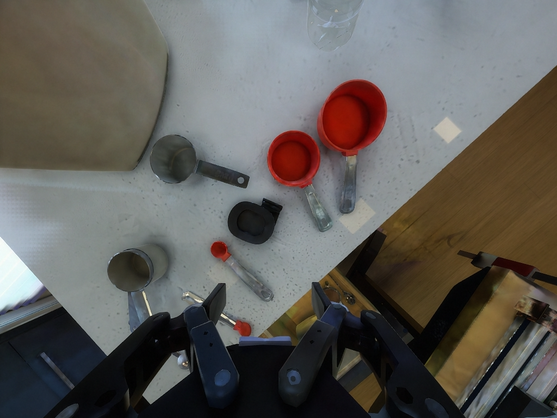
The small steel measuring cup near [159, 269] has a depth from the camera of 9.2 in.
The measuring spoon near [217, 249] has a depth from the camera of 9.7 in.
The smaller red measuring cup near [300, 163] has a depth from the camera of 9.2 in.
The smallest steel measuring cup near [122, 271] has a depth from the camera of 9.3 in.
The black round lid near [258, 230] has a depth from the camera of 9.2 in.
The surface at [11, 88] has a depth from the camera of 4.7 in.
